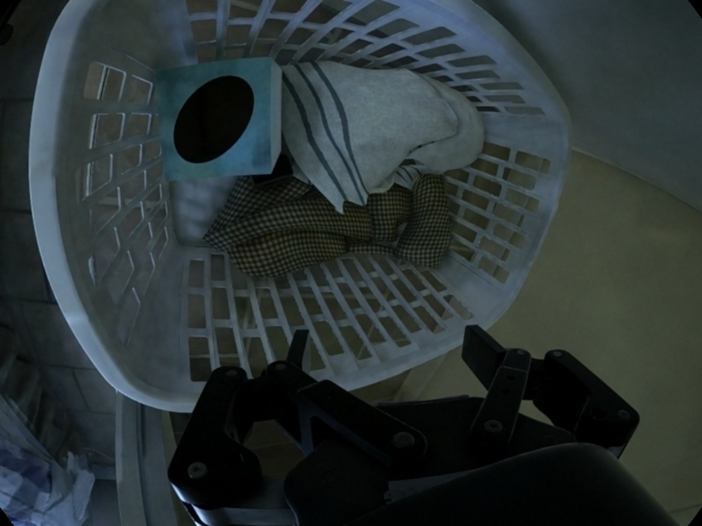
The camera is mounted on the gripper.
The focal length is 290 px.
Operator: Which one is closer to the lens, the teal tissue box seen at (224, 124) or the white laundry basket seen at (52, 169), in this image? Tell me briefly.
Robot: The white laundry basket is closer.
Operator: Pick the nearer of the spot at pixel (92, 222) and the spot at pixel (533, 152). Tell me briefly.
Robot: The spot at pixel (92, 222), I think.
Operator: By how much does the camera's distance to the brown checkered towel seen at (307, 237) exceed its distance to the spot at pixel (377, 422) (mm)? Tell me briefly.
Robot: 367 mm.
